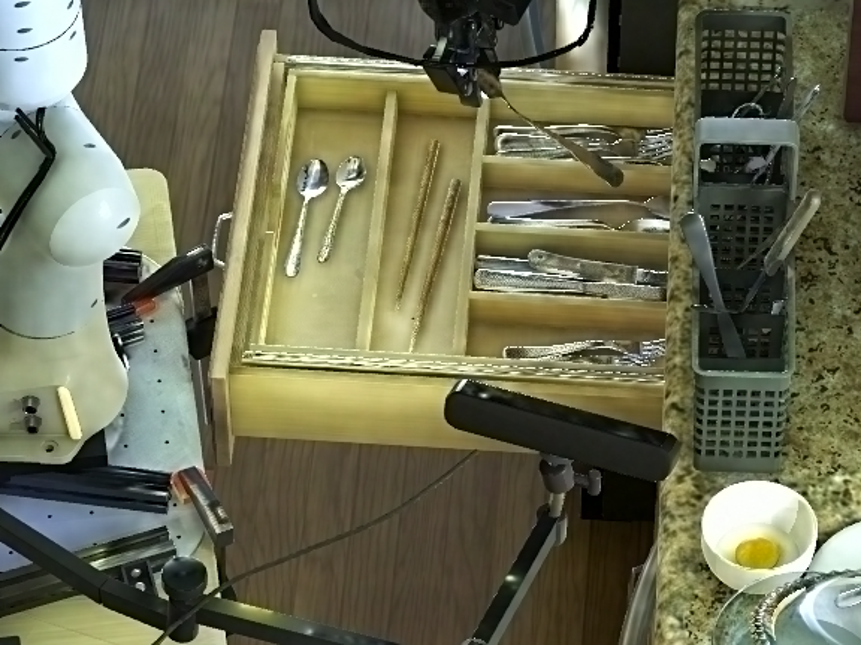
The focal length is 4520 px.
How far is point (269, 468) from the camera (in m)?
5.459
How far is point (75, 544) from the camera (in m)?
4.318
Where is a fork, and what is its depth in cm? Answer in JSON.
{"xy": [633, 148], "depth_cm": 470.3}
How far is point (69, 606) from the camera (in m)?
4.275
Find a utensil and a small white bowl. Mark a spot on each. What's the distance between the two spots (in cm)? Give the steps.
Utensil: pixel (694, 233), depth ≈ 423.2 cm
Small white bowl: pixel (739, 523), depth ≈ 421.9 cm
Difference across the image ≈ 27.4 cm
Depth difference = 423.2 - 421.9 = 1.3 cm
Total distance = sqrt(difference across the image^2 + depth difference^2) = sqrt(27.4^2 + 1.3^2) = 27.4 cm
